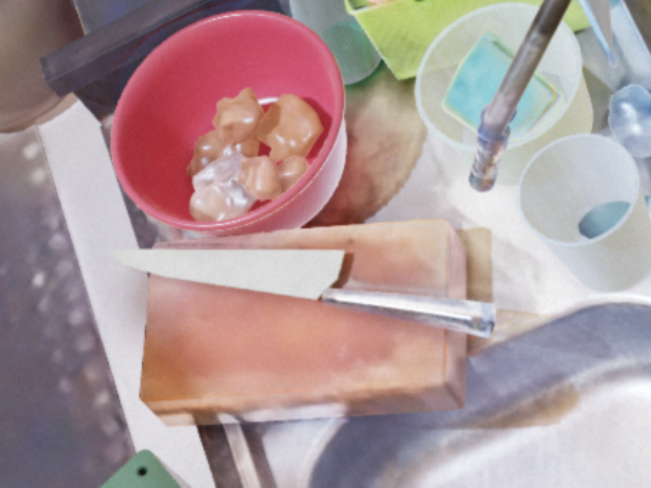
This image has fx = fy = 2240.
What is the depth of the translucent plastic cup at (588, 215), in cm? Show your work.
Actual size: about 8.8 cm
Edges: (552, 252), (637, 167)
Size in the image = sqrt((637 - 552)^2 + (252 - 167)^2) = 120 px
Distance = focal length * actual size / size in the image = 2240 * 8.8 / 120 = 164.3 cm
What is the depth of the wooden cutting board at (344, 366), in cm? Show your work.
Actual size: about 25.2 cm
Edges: (143, 348), (465, 377)
Size in the image = sqrt((465 - 143)^2 + (377 - 348)^2) = 323 px
Distance = focal length * actual size / size in the image = 2240 * 25.2 / 323 = 174.8 cm
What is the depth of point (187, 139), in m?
1.884
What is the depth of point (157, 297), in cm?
176.4
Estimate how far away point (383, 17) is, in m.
1.774
